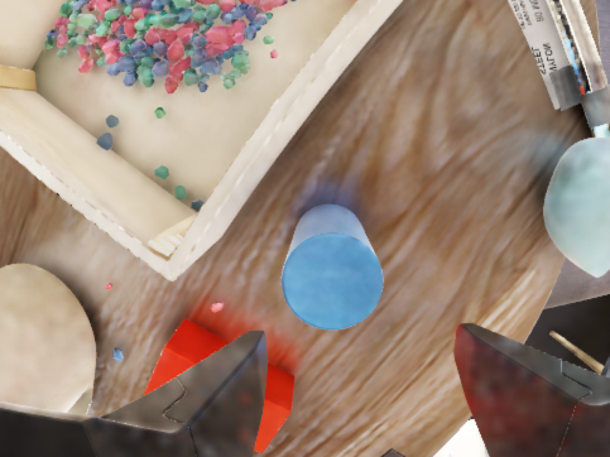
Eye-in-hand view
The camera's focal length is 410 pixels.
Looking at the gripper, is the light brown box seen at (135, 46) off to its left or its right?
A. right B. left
B.
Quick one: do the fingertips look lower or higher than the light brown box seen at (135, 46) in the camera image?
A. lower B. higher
A.
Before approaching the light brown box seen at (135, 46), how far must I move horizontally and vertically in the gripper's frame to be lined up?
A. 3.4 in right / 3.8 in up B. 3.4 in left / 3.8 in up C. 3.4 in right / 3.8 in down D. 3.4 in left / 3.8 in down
B.
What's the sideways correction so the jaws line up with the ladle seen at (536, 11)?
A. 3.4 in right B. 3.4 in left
A.
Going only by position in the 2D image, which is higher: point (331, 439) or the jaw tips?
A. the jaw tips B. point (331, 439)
A.
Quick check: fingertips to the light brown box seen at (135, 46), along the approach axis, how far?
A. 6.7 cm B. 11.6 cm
A.
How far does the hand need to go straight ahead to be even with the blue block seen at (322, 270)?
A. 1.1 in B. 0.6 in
B.
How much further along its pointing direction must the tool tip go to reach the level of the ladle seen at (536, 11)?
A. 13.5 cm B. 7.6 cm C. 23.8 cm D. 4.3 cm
B.
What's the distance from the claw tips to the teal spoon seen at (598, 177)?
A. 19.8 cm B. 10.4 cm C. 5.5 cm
B.
